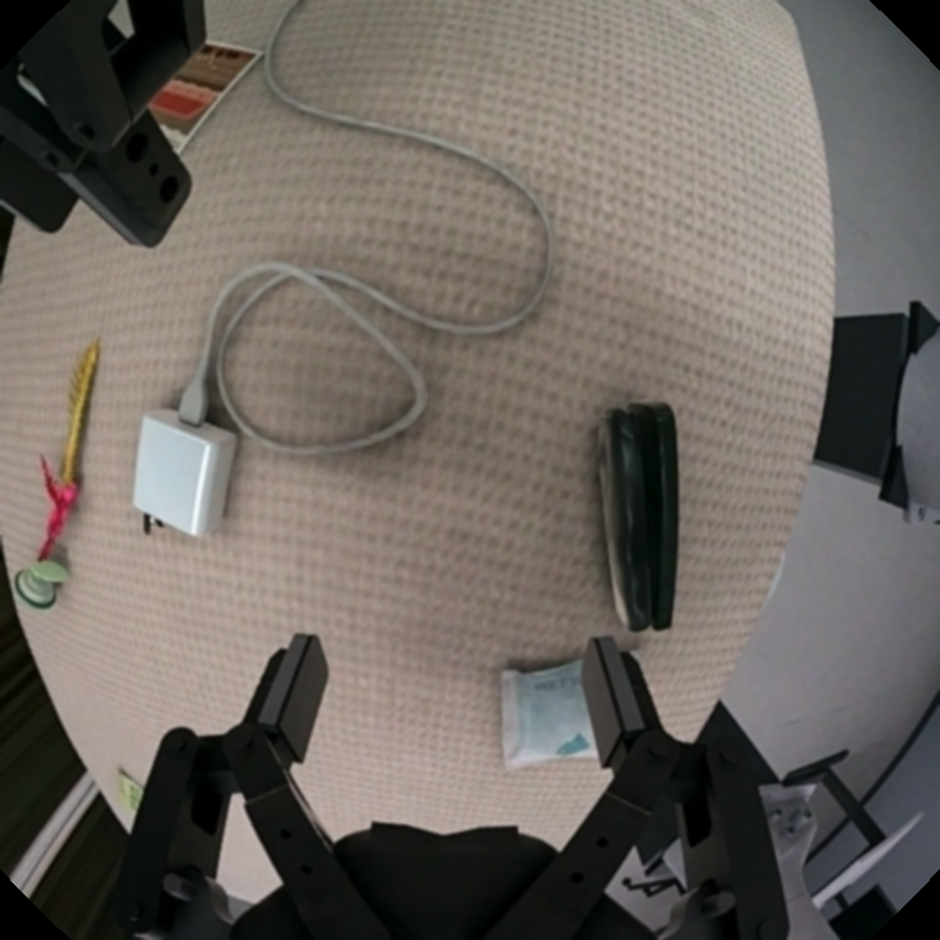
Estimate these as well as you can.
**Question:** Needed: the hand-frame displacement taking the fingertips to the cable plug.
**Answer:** left by 13.1cm, then up by 5.9cm, then forward by 7.8cm

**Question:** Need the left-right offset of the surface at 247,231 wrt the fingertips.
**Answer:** left by 11.0cm

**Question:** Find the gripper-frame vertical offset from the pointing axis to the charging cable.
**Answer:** up by 10.8cm

